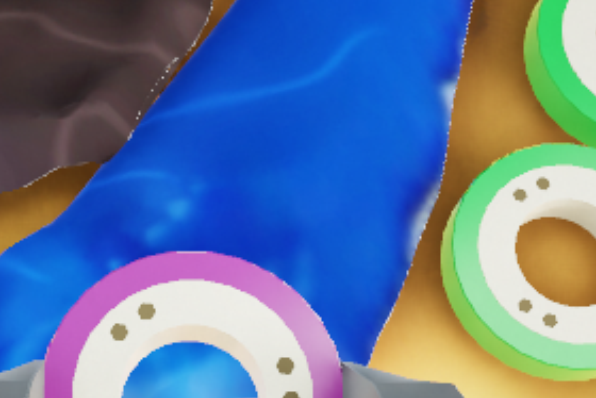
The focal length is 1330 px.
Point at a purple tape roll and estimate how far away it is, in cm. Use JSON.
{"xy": [77, 373], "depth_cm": 22.7}
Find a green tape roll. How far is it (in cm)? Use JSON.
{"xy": [573, 173], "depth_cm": 29.7}
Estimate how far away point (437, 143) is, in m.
0.302
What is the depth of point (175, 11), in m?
0.297
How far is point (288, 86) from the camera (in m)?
0.294
